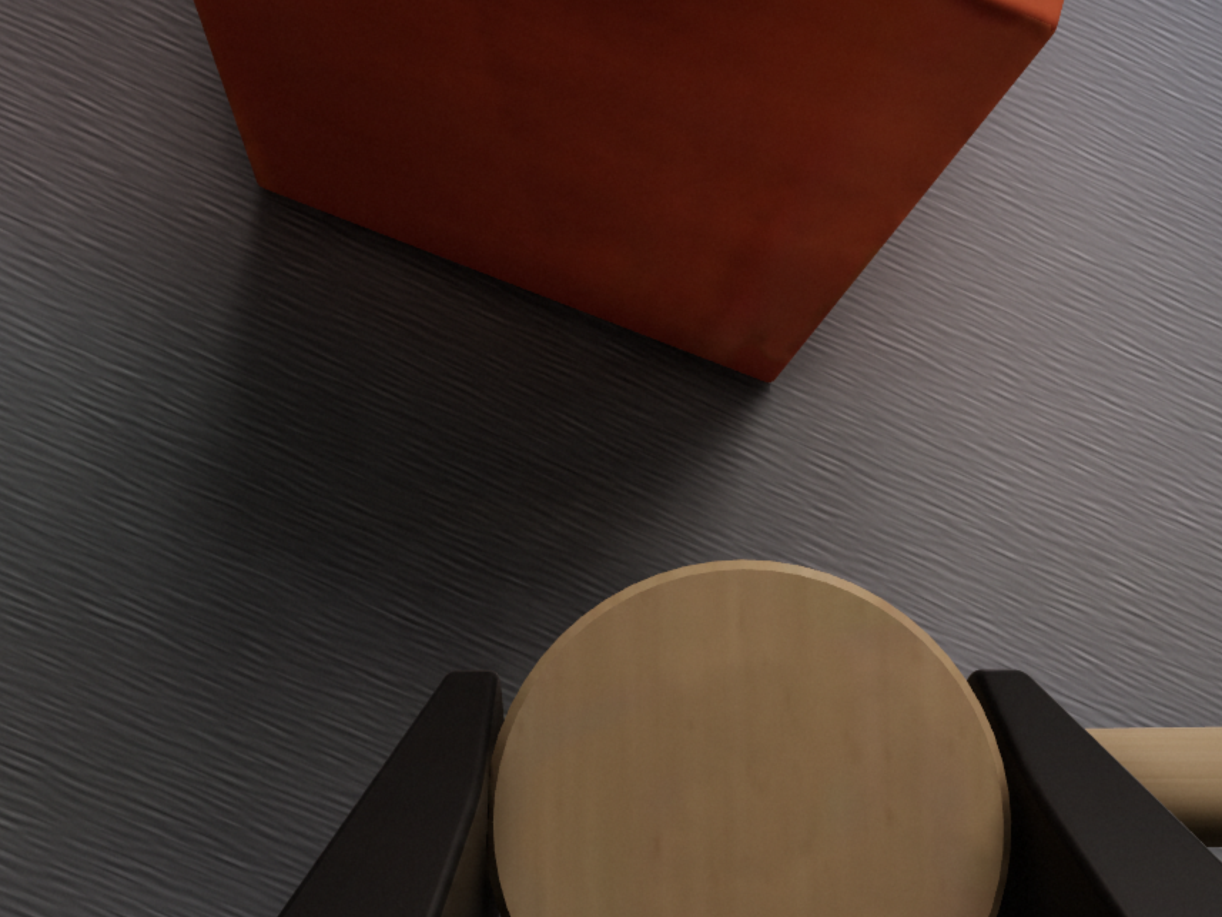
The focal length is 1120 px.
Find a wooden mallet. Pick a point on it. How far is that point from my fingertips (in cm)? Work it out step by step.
Where the fingertips would meet: pixel (706, 711), depth ≈ 9.5 cm
Wooden mallet: pixel (653, 862), depth ≈ 8.0 cm
Forward = object depth - fingertip depth = 8.0 - 9.5 = -1.5 cm
Right of the fingertips ≈ -0.5 cm
Down from the fingertips ≈ 1.0 cm
Distance = √(forward² + right² + down²) = √((-1.5)² + (-0.5)² + 1.0²) = 1.9 cm
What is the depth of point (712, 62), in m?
0.12
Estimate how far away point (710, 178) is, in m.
0.14
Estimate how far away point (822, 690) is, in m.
0.08
